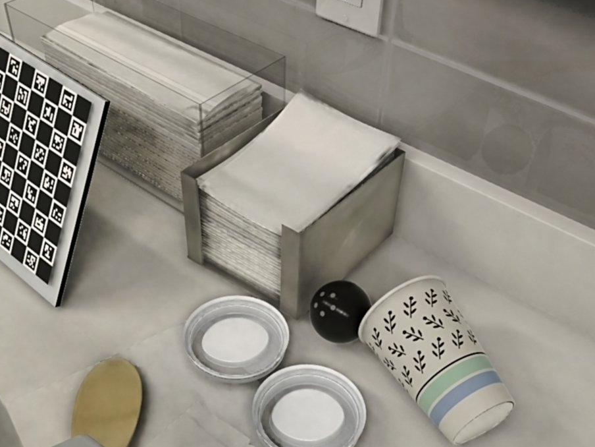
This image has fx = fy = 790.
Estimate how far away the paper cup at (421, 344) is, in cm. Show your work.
True size ≈ 13.7 cm
Edges: (390, 290), (475, 437)
Size in pixels = √((475 − 390)² + (437 − 290)²) = 170 px
Depth = focal length × true size ÷ size in pixels = 790 × 13.7 ÷ 170 = 63.7 cm
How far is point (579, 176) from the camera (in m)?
0.675
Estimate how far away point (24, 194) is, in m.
0.739
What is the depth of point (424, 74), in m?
0.721
